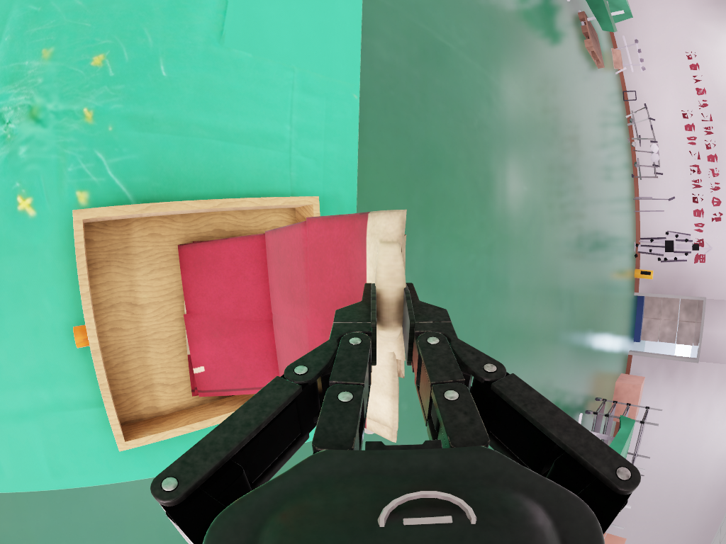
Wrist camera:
The camera sees the spot at pixel 383,5 at a depth of 1.401 metres.
A straight line from the spot at pixel 231,83 to the spot at pixel 247,273 would be 0.203 metres long.
The camera sees the spot at pixel 187,74 at a depth of 0.308 metres.
From where the picture was taken, the spot at pixel 304,148 is about 0.405 metres away.
The spot at pixel 300,240 sits 0.247 metres from the camera.
